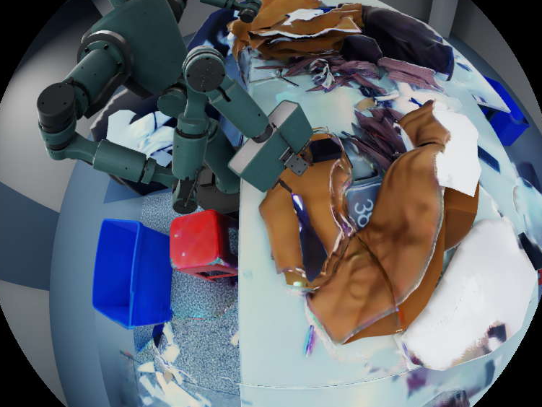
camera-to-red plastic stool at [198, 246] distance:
82cm
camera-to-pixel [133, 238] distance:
143cm
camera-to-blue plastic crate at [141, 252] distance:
102cm
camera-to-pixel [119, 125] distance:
133cm
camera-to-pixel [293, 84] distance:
73cm
